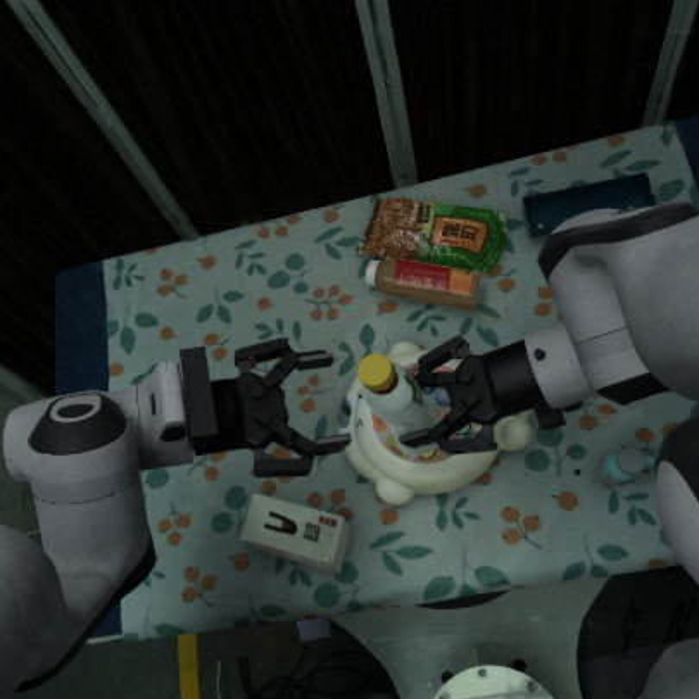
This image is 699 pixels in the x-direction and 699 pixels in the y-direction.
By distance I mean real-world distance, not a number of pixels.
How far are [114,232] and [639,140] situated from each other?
1.017 m

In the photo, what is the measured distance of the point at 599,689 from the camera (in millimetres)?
1318

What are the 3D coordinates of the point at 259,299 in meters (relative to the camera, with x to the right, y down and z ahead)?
(-0.140, -0.078, 1.219)

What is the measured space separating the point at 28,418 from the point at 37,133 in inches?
31.04

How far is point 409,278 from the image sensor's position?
1.136 meters

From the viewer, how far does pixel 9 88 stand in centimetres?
125.6

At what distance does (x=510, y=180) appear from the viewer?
1219mm

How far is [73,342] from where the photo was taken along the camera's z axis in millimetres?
1253

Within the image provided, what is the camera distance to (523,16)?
1443mm

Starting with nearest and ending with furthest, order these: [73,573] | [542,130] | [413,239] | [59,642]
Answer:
[59,642] → [73,573] → [413,239] → [542,130]

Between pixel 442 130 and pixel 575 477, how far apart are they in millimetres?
1001

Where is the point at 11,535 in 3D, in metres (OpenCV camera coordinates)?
(-0.212, 0.117, 0.479)

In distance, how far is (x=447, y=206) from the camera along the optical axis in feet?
3.914

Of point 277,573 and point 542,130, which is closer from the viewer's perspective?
point 277,573

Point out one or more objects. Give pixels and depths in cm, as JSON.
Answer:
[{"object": "white box", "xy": [285, 530], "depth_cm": 101.4}, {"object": "light blue toy mallet", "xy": [620, 468], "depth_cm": 96.1}, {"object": "white drink bottle", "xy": [416, 416], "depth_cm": 86.4}, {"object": "brown drink bottle", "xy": [416, 278], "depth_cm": 113.4}]

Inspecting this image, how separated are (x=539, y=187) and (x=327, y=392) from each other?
0.442 m

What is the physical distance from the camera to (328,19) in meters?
1.472

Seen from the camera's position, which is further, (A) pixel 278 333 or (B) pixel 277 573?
(A) pixel 278 333
